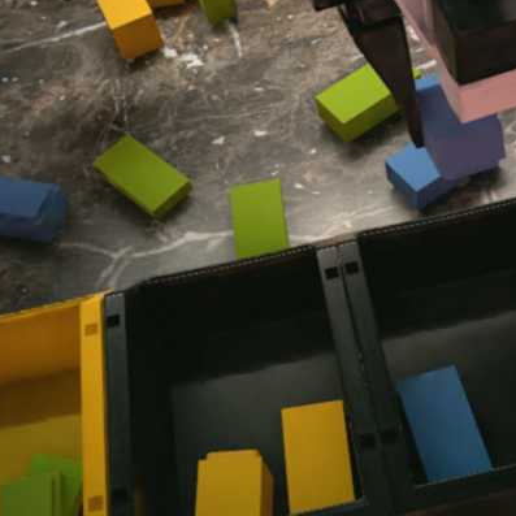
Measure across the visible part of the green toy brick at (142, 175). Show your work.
True size: about 3.3 cm
Endpoints: (126, 196), (157, 156)
Size in pixels = sqrt((157 - 126)^2 + (196 - 156)^2) = 51 px
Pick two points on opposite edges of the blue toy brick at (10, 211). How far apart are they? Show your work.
True size: about 3.6 cm
Endpoints: (7, 234), (16, 179)
Size in pixels = sqrt((16 - 7)^2 + (234 - 179)^2) = 56 px
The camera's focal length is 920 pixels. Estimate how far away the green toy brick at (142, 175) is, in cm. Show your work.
Depth = focal length * true size / size in pixels = 920 * 3.3 / 51 = 59.5 cm
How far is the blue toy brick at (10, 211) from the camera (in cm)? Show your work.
Depth = focal length * true size / size in pixels = 920 * 3.6 / 56 = 59.1 cm
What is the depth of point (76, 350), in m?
0.520
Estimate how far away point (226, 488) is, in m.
0.441
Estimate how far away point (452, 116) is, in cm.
42.6
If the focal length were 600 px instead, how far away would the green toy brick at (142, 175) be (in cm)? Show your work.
Depth = focal length * true size / size in pixels = 600 * 3.3 / 51 = 38.8 cm
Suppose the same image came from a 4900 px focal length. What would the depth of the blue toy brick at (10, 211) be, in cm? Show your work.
Depth = focal length * true size / size in pixels = 4900 * 3.6 / 56 = 315.0 cm
